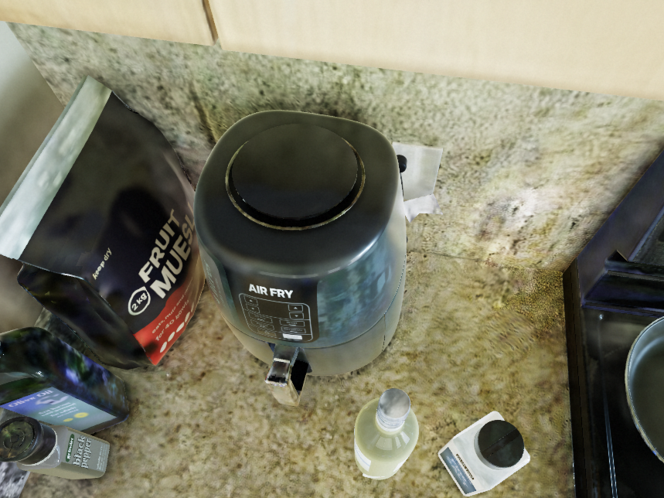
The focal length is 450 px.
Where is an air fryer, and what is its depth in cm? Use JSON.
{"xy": [343, 360], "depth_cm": 64.9}
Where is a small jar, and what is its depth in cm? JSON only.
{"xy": [87, 462], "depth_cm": 61.9}
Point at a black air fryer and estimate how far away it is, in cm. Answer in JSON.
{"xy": [296, 233], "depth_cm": 47.5}
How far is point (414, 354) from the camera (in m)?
0.762
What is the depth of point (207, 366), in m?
0.743
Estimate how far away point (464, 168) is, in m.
0.648
